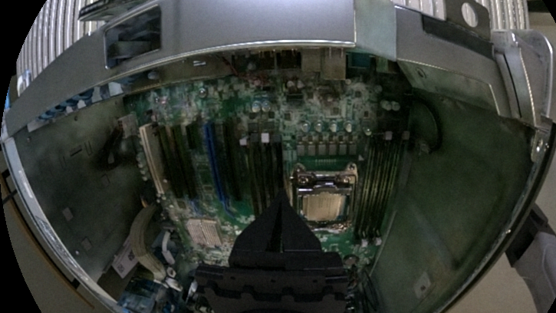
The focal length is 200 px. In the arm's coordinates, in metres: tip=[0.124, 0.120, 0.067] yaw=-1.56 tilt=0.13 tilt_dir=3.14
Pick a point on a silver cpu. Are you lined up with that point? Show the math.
Silver cpu: pixel (335, 210)
Spot straight below the gripper: (284, 172)
Offset right in the picture ≈ 0.057 m
Offset up in the picture ≈ -0.047 m
Picture right, in the arm's axes = (cos(yaw), sin(yaw)) = (cos(-1.56), sin(-1.56)) = (0.011, -1.000)
Picture up, in the arm's axes = (-sin(yaw), cos(yaw)) = (1.000, 0.011)
Move = offset right × picture right + offset up × picture up = 0.057 × (0.011, -1.000) + (-0.047) × (1.000, 0.011) = (-0.046, -0.058) m
Target = tip + move = (0.124, 0.120) + (-0.046, -0.058) = (0.078, 0.062) m
Distance to move = √((-0.046)² + (-0.058)²) = 0.074 m
Lined up (within 0.02 m)? 0.074 ≥ 0.02, so no
